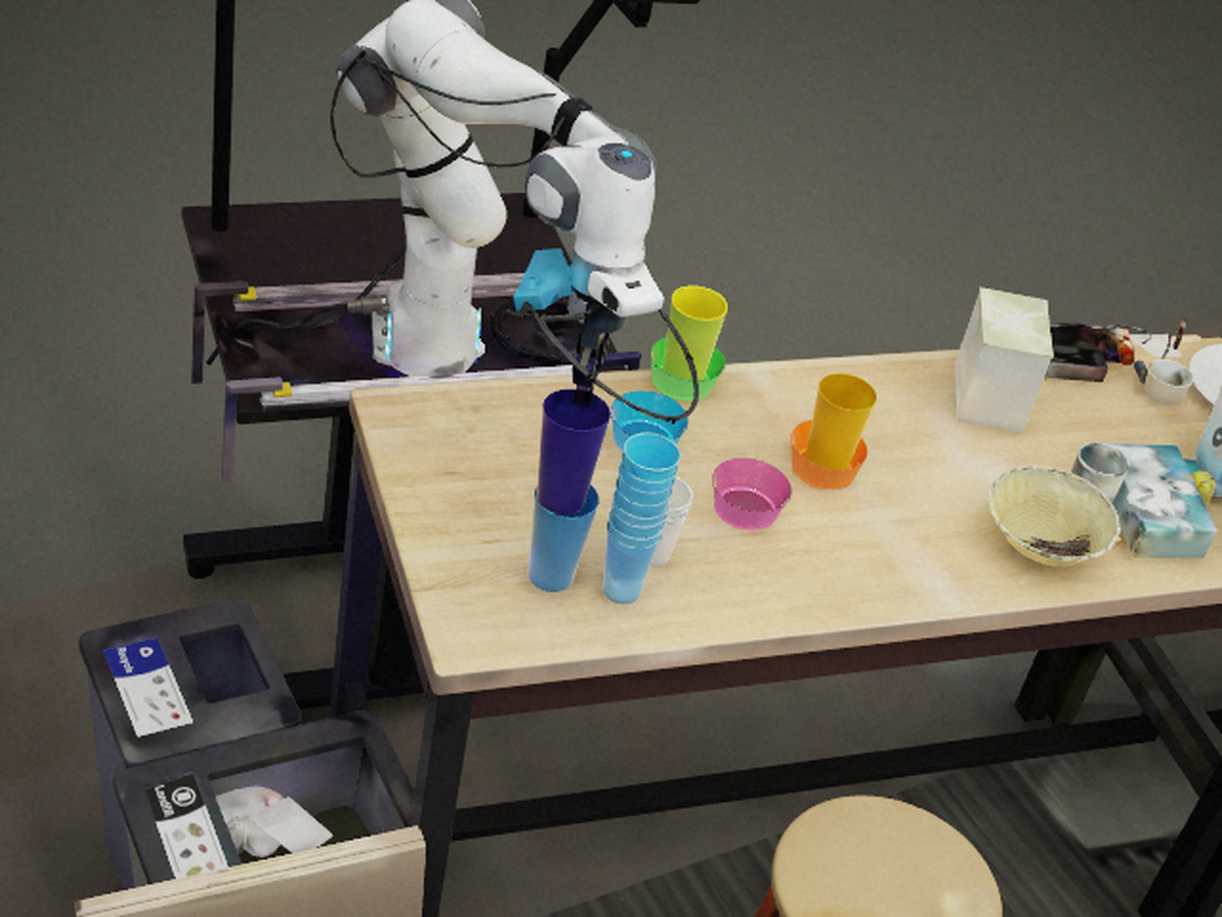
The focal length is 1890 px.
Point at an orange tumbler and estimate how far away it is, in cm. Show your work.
Position in the image: (837, 413)
Edges: (812, 416), (864, 426)
Apparent size = sqrt((864 - 812)^2 + (426 - 416)^2) = 53 px
True size ≈ 7.8 cm
Depth = focal length * true size / apparent size = 1890 * 7.8 / 53 = 278.2 cm
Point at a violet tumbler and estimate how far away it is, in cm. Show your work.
Position in the image: (581, 430)
Edges: (568, 513), (577, 403)
Apparent size = sqrt((577 - 568)^2 + (513 - 403)^2) = 110 px
True size ≈ 14.6 cm
Depth = focal length * true size / apparent size = 1890 * 14.6 / 110 = 250.9 cm
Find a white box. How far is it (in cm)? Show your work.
Position in the image: (997, 354)
Edges: (990, 427), (1017, 294)
Apparent size = sqrt((1017 - 990)^2 + (427 - 294)^2) = 136 px
True size ≈ 22.0 cm
Depth = focal length * true size / apparent size = 1890 * 22.0 / 136 = 305.7 cm
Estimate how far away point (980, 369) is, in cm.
297.4
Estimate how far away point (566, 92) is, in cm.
245.6
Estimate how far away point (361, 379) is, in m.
3.058
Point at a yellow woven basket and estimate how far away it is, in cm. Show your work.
Position in the image: (1043, 514)
Edges: (992, 515), (1118, 515)
Apparent size = 1118 - 992 = 126 px
True size ≈ 18.2 cm
Depth = focal length * true size / apparent size = 1890 * 18.2 / 126 = 273.0 cm
